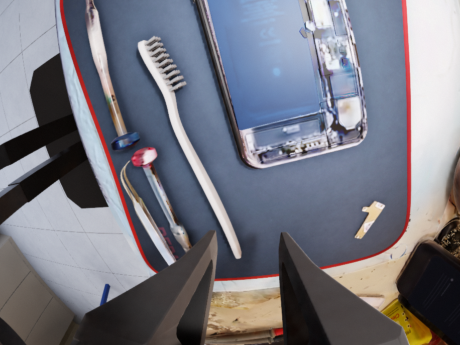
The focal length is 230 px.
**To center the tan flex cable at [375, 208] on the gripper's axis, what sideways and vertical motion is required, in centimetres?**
right by 9.3, down by 1.3

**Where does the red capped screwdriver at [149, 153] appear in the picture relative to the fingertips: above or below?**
above

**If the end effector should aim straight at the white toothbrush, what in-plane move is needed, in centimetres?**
left by 5.5, up by 8.9

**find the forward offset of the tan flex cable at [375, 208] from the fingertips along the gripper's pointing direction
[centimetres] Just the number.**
3.9

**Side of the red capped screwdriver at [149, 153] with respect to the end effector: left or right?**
left

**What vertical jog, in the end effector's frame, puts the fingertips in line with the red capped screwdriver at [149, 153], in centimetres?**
up by 3.3

